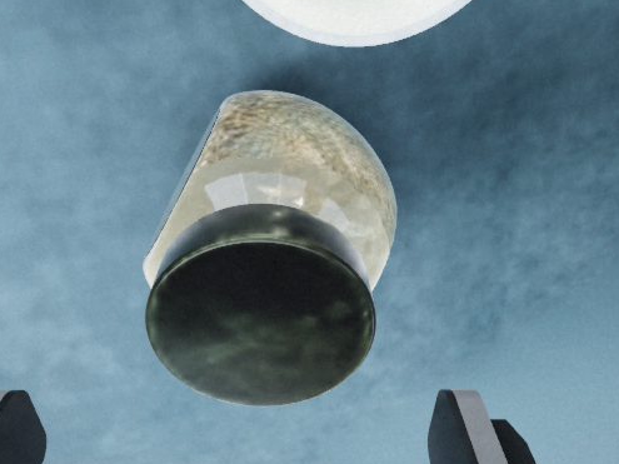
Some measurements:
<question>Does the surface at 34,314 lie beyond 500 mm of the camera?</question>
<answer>Nope.</answer>
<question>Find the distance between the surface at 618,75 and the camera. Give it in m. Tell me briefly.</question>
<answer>The estimated depth of the surface at 618,75 from the camera is 0.199 m.</answer>
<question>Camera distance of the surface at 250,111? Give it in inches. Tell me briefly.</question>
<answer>In camera coordinates, the surface at 250,111 has a depth of 5.8 in.</answer>
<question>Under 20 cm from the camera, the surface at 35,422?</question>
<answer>Yep.</answer>
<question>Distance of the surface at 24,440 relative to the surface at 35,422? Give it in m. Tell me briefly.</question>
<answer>The surface at 24,440 lies at a distance from the surface at 35,422 of about 0.005 m.</answer>
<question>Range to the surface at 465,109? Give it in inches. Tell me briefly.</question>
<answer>The estimated depth of the surface at 465,109 from the camera is 8.0 in.</answer>
